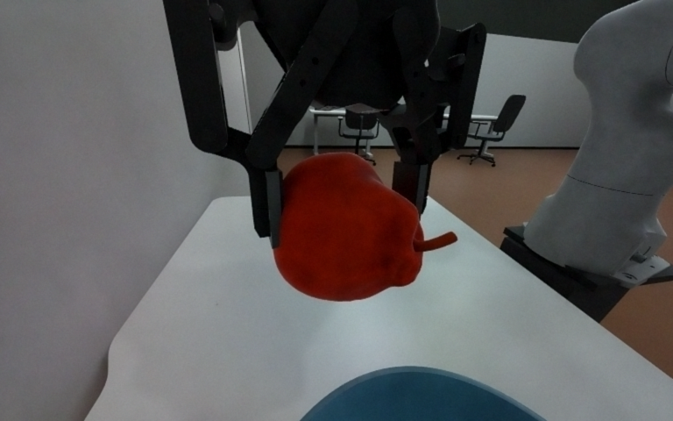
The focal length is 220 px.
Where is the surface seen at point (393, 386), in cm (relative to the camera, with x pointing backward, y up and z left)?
(-11.0, -8.7, -2.8)

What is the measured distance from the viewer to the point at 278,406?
0.669 feet

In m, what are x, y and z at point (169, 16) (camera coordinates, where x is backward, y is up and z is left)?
(-0.067, 0.059, 0.050)

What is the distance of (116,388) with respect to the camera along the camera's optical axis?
0.21 meters

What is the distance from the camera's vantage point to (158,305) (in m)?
0.29

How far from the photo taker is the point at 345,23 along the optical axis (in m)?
0.08

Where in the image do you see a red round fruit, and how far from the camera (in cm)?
(349, 220), 9.2 cm

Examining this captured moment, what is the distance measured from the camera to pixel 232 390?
0.21 m

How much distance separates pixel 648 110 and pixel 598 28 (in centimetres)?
14.3

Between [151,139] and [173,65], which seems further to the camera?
[173,65]

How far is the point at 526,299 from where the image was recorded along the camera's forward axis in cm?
32.8

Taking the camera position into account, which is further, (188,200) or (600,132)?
(188,200)

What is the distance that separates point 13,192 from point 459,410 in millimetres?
333

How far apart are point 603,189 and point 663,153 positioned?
0.07 meters

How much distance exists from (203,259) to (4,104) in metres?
0.27

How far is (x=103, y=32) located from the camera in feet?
0.85

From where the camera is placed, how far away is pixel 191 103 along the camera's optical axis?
0.07m

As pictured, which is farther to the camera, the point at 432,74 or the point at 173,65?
the point at 173,65
